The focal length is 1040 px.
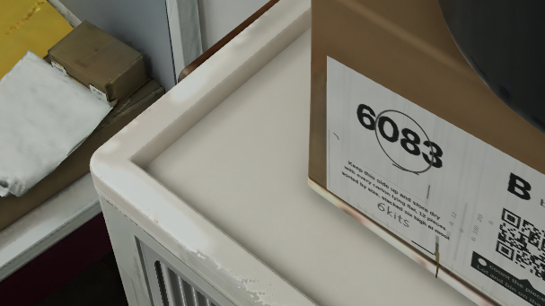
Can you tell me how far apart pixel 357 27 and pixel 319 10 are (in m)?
0.022

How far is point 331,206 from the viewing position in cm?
57.7

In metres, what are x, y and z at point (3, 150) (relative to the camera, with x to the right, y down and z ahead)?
(-0.392, -0.004, 1.502)

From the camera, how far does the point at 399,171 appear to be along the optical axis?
0.497m

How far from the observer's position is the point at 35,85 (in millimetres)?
1573

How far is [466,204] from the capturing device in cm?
47.6

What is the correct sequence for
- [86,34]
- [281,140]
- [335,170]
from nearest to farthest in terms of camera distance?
1. [335,170]
2. [281,140]
3. [86,34]

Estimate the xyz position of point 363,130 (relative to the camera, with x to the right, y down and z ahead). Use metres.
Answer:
(0.043, -0.011, 0.495)

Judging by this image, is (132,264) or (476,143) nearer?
(476,143)

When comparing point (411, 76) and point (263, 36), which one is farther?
point (263, 36)

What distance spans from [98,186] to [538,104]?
0.288m

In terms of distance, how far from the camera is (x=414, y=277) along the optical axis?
549 millimetres

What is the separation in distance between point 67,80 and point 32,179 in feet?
0.598

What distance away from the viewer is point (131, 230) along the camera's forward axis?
595mm

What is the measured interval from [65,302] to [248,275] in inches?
72.96

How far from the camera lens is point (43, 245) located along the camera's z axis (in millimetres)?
1539

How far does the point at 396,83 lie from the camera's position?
45.5cm
